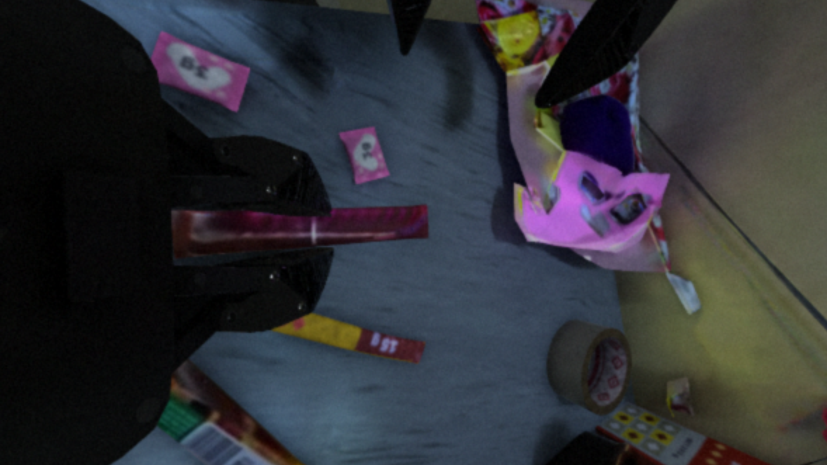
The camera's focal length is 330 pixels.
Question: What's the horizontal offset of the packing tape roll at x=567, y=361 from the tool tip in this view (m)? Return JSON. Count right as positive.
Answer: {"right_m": 0.188}

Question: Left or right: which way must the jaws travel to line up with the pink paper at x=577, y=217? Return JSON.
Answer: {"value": "right"}

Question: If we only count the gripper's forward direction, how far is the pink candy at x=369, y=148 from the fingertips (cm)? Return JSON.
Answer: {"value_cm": 5.7}

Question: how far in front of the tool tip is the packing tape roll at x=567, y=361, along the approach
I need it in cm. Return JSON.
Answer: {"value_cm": 16.3}

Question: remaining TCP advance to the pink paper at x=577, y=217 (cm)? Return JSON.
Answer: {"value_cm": 14.7}

